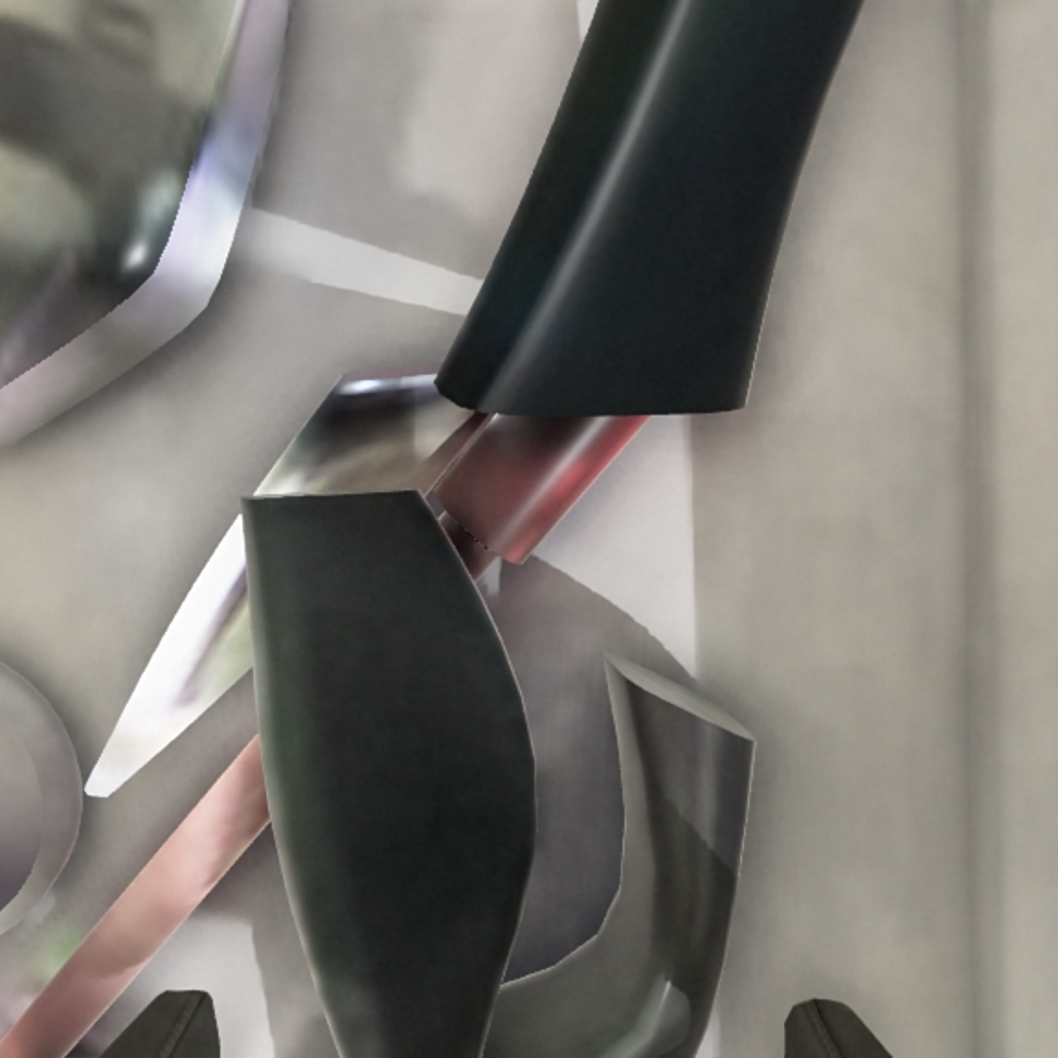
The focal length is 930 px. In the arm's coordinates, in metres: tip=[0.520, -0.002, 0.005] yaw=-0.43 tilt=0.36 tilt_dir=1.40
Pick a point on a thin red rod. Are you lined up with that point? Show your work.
Thin red rod: pixel (208, 851)
Spot straight below the gripper: (517, 921)
Offset right in the picture ≈ -0.036 m
Offset up in the picture ≈ 0.010 m
Picture right, in the arm's axes = (cos(yaw), sin(yaw)) = (cos(-0.43), sin(-0.43)) = (0.909, -0.417)
Picture up, in the arm's axes = (-sin(yaw), cos(yaw)) = (0.417, 0.909)
Move = offset right × picture right + offset up × picture up = -0.036 × (0.909, -0.417) + 0.010 × (0.417, 0.909) = (-0.029, 0.024) m
Goal = tip + move = (0.520, -0.002) + (-0.029, 0.024) = (0.491, 0.022) m
Distance to move = √((-0.029)² + 0.024²) = 0.038 m
Lined up (within 0.02 m)? 0.038 ≥ 0.02, so no
